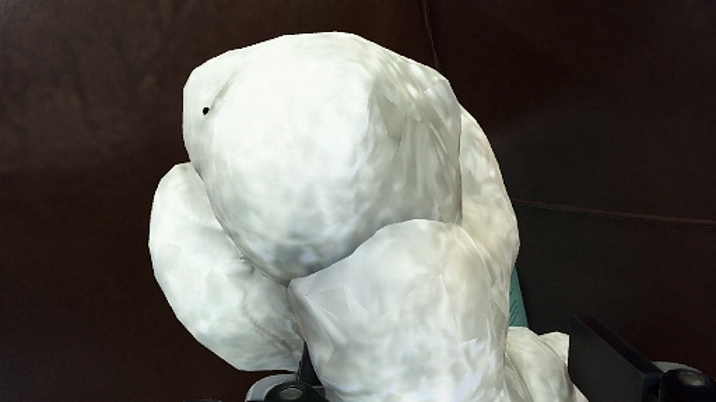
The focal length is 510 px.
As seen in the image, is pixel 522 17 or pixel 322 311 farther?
pixel 522 17

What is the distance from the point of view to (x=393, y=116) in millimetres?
113

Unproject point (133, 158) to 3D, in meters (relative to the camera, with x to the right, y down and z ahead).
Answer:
(-0.098, -0.019, 0.221)

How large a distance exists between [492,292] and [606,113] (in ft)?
0.66

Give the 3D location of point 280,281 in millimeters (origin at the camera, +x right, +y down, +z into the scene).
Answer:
(-18, 19, 120)

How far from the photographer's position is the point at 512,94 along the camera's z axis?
1.064 feet

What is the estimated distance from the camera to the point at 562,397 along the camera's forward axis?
152 mm

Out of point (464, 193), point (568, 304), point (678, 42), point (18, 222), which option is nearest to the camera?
point (464, 193)

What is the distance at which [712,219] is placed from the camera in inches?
10.76

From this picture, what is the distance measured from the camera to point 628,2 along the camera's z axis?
25.4 centimetres

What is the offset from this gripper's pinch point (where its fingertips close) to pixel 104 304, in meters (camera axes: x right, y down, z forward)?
(-0.138, 0.000, 0.048)

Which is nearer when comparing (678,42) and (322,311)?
(322,311)

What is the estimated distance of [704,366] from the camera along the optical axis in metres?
0.32

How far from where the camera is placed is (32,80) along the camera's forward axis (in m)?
0.20

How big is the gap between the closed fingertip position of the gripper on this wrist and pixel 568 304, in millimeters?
243

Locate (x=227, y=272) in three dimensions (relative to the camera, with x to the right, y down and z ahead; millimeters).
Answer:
(-37, 21, 145)

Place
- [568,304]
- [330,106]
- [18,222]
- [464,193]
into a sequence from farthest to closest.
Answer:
[568,304] > [18,222] > [464,193] > [330,106]

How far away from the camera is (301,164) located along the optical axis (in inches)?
3.93

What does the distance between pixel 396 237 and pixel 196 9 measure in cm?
18.3

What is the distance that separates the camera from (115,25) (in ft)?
0.72

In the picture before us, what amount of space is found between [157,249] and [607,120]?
25.0 centimetres

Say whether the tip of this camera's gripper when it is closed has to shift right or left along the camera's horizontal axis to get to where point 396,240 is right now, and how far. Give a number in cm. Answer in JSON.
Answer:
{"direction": "left", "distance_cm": 2.0}

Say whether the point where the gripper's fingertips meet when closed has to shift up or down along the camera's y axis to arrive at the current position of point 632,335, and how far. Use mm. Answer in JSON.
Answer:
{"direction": "down", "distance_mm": 47}

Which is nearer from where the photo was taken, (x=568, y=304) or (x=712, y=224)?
(x=712, y=224)

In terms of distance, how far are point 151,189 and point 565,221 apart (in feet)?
0.85

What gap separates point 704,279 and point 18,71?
1.180ft

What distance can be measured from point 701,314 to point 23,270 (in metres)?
0.35
